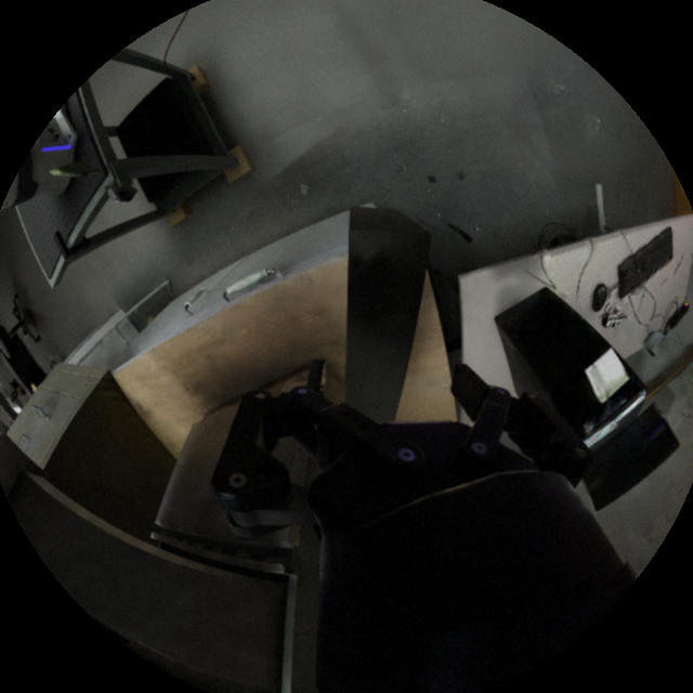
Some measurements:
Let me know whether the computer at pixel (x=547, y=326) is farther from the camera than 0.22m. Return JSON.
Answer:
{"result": true}
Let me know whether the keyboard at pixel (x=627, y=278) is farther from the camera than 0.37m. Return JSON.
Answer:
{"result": true}
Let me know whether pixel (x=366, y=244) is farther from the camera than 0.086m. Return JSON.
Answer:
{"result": true}
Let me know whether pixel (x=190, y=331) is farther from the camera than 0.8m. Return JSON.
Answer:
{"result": false}
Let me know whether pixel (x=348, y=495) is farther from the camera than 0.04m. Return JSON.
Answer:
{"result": true}
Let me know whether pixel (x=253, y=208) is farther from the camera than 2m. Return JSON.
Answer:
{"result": false}
